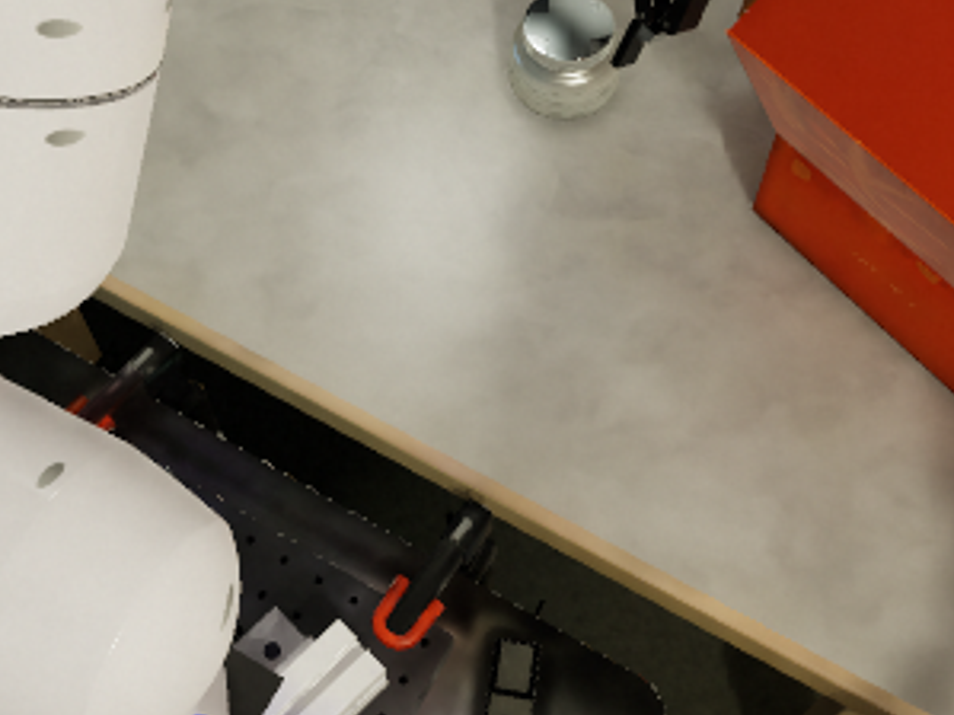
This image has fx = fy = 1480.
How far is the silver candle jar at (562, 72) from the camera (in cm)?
105.3
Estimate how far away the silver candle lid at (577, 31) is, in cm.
102.5
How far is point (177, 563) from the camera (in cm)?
49.5
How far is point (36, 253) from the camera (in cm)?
45.1
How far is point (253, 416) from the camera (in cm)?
176.9
